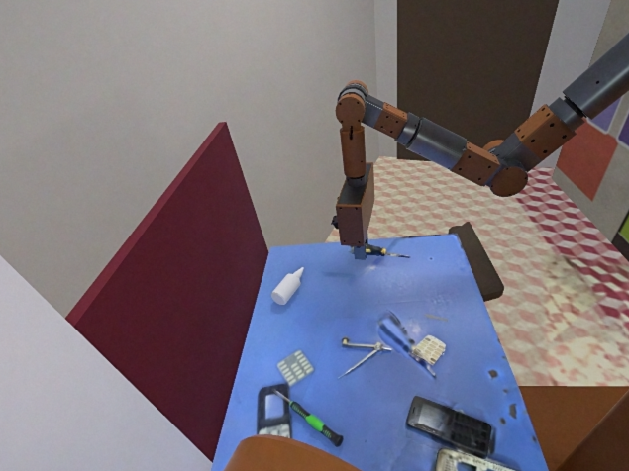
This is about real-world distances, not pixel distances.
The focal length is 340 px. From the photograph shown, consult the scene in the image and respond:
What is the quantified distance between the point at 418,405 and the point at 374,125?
43.8 centimetres

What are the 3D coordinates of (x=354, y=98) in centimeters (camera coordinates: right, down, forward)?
(6.7, -21.0, 51.3)

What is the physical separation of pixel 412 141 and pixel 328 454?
1.858 ft

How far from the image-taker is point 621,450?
49.4 centimetres

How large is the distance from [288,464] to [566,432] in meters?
1.071

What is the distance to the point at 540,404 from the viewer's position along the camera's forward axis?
847 millimetres

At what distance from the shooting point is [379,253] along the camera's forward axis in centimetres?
69.2

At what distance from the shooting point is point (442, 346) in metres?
0.522

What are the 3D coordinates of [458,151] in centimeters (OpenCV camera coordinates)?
(24.7, -14.1, 54.8)

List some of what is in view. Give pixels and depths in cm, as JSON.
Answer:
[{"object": "small black phone", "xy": [459, 427], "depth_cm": 41.8}]

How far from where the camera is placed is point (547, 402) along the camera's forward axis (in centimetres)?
84.7

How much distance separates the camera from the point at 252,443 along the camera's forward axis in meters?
0.070

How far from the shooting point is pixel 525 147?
0.562 meters

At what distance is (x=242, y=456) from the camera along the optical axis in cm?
6.9
